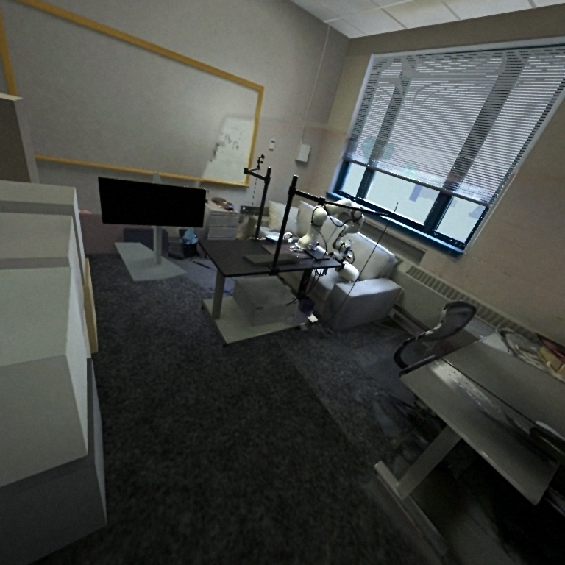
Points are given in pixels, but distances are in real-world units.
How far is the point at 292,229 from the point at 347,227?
1.488 metres

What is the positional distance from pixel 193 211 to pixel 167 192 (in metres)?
0.179

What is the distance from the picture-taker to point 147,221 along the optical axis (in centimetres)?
152.5

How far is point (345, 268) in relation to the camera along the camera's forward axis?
2.843 metres

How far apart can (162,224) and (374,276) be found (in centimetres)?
232.4

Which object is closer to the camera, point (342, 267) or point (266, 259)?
point (266, 259)

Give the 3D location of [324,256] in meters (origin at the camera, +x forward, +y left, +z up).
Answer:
(2.469, -0.396, 0.244)

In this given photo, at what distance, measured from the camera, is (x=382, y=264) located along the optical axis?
3017mm

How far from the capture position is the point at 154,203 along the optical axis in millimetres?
1491

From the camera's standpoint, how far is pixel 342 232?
2.608 metres

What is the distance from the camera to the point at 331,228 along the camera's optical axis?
12.011 ft

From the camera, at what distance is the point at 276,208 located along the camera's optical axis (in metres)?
3.872

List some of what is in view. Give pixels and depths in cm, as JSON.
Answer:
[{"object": "filing cabinet drawer", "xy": [214, 221], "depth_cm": 332.0}]

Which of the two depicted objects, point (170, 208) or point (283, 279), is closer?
point (170, 208)

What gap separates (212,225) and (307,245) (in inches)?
57.05

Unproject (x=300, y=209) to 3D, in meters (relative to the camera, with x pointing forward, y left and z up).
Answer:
(4.093, -0.280, 1.136)

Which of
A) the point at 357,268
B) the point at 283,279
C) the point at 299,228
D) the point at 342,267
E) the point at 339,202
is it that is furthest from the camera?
the point at 299,228

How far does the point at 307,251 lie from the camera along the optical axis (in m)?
2.477
